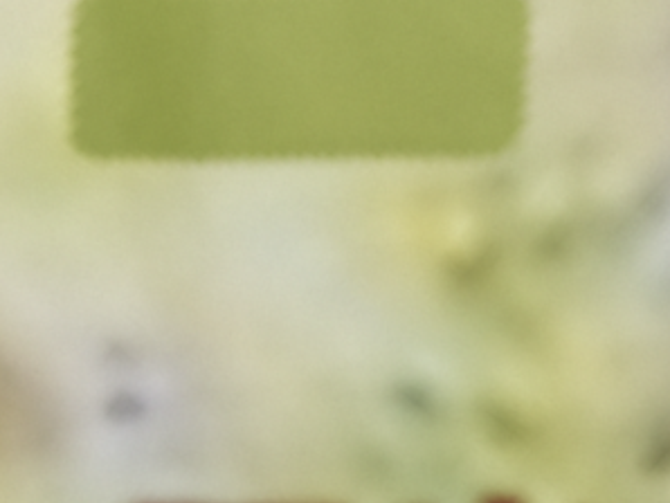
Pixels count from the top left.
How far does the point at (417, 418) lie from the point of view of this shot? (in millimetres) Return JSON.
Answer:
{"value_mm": 96}
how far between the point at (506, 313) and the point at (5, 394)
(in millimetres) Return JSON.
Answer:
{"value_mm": 30}
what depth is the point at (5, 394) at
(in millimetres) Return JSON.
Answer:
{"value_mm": 97}
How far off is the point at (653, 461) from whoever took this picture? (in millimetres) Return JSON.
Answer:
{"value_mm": 96}
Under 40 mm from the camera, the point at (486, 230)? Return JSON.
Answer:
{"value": false}
